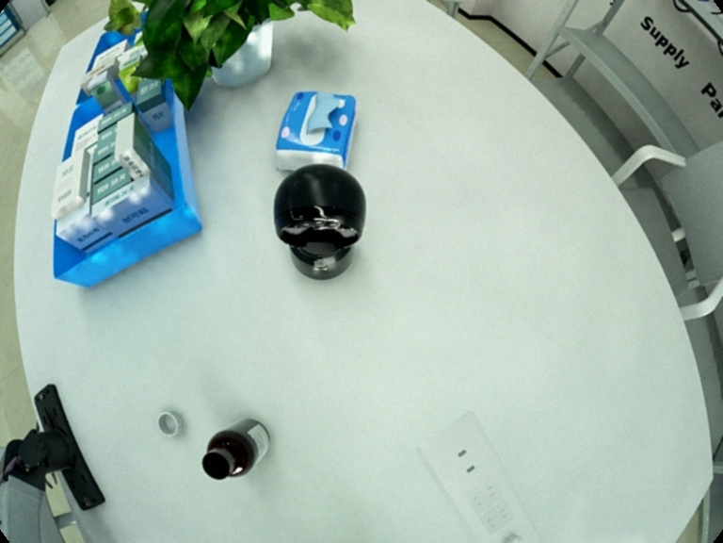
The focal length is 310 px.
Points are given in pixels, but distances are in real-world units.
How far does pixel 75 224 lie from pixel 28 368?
29.1 cm

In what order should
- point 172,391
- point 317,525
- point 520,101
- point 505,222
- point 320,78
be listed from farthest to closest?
point 520,101 > point 320,78 > point 505,222 > point 172,391 > point 317,525

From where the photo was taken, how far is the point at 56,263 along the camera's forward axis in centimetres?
27.2

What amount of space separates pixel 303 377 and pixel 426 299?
175 millimetres

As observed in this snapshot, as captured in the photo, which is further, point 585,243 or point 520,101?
point 520,101

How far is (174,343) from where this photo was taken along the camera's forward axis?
1.073 feet

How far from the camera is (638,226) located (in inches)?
17.67

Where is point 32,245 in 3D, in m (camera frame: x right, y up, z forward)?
(-0.627, 0.049, 0.338)

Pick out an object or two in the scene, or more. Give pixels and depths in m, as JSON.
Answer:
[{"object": "black rounded gadget", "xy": [327, 204], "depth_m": 0.248}, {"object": "dark brown medicine bottle", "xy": [242, 450], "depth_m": 0.224}, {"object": "flat white medicine box", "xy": [67, 174], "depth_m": 0.277}, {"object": "white power strip", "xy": [459, 461], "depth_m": 0.311}]

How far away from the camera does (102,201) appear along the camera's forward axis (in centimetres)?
29.0

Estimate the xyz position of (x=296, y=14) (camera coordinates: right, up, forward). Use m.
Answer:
(-0.160, 0.628, 0.552)

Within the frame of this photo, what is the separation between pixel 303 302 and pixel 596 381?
0.45 m

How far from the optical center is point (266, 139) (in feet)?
1.39

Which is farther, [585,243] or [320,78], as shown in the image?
[320,78]

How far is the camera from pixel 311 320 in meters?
0.35

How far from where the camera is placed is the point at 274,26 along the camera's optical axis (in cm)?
52.9

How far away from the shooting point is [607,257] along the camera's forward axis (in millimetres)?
416

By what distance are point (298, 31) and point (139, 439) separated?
31.64 inches
